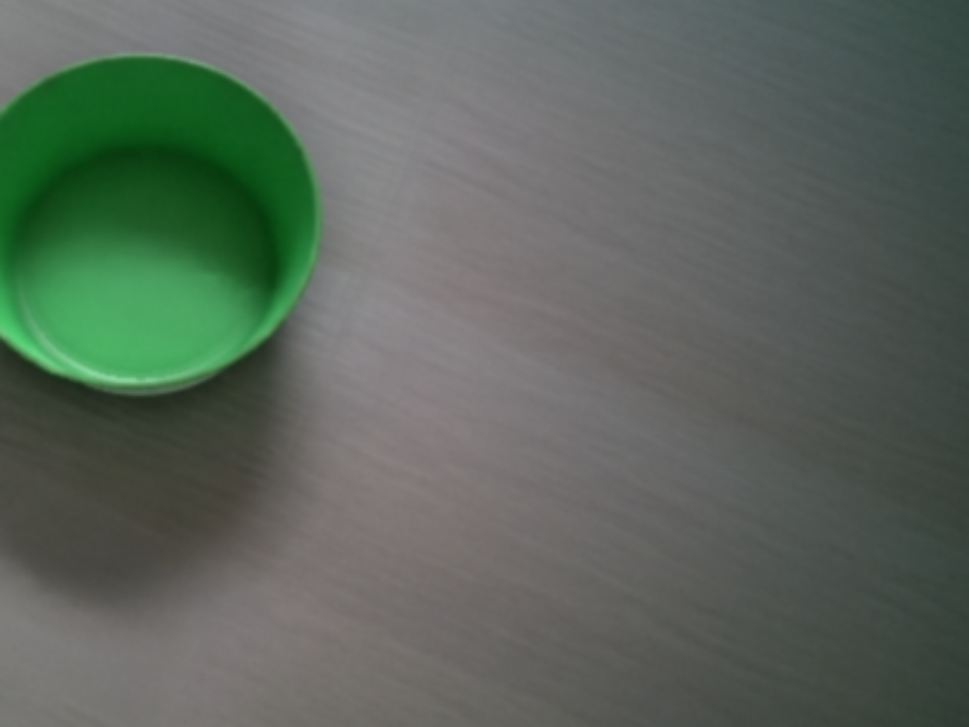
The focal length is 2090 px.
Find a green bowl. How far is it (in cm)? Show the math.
Position in the image: (209, 224)
Opposite edges: (11, 346), (261, 96)
Span in the image = sqrt((261 - 11)^2 + (346 - 96)^2) = 354 px
True span: about 11.2 cm
Depth = focal length * true span / span in the image = 2090 * 11.2 / 354 = 66.1 cm
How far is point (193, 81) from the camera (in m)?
0.67
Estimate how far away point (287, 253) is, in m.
0.67
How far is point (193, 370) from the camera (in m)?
0.67
